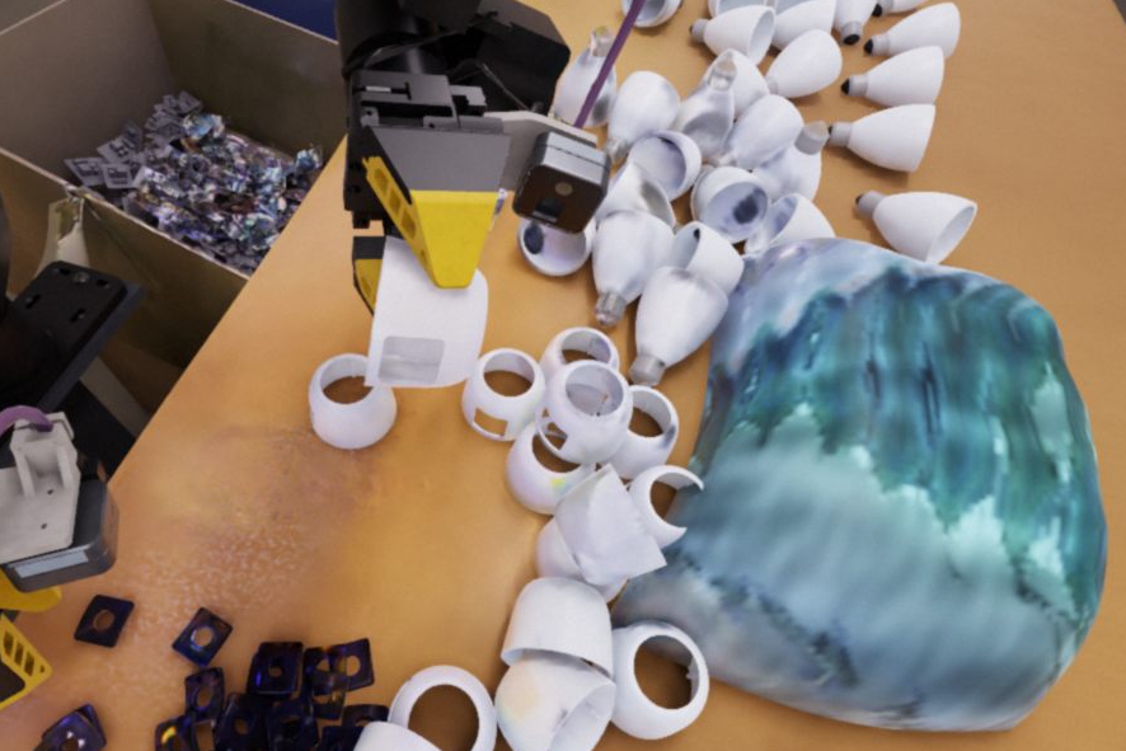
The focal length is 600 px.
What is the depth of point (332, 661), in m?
0.377
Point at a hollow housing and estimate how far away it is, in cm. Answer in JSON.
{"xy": [413, 309], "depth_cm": 24.0}
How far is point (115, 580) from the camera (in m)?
0.400
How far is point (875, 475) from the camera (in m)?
0.348
